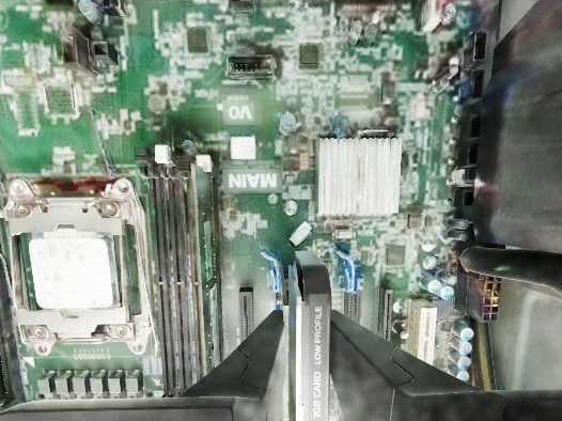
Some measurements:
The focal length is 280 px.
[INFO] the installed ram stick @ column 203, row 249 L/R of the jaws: left
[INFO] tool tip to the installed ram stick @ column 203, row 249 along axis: 0.035m
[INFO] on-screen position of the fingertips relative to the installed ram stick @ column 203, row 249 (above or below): below
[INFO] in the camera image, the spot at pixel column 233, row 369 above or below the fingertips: below
